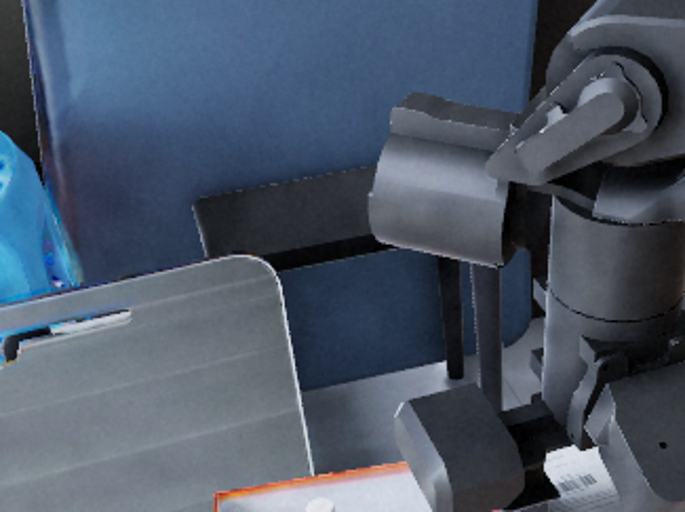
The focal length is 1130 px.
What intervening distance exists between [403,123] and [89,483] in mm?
807

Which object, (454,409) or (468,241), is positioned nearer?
(468,241)

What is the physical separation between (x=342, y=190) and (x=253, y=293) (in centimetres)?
28.7

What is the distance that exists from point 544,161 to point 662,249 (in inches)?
2.51

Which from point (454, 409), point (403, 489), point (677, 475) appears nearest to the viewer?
point (677, 475)

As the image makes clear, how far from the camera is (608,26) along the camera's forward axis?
1.295 feet

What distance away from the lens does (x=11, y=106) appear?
2260 mm

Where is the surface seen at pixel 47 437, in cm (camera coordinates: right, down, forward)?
(-29.8, 18.3, 114.4)

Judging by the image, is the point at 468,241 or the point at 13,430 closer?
the point at 468,241

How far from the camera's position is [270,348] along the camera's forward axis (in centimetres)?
118.0

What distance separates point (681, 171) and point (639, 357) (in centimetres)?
8.2

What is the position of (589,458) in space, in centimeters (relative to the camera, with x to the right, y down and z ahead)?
(13.0, 10.6, 58.8)

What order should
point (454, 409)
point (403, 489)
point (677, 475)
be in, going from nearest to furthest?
point (677, 475), point (454, 409), point (403, 489)

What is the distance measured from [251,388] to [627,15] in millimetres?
849

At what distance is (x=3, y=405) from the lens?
1.12 metres

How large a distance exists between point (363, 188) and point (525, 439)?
0.91 meters

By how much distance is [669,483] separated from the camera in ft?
1.43

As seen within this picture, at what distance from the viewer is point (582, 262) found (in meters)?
0.45

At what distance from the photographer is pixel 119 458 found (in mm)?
1172

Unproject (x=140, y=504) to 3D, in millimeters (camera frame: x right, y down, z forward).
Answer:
(-214, 263, 1194)

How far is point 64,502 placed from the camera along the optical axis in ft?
3.84

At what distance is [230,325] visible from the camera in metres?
1.16

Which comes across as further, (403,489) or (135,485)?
(135,485)
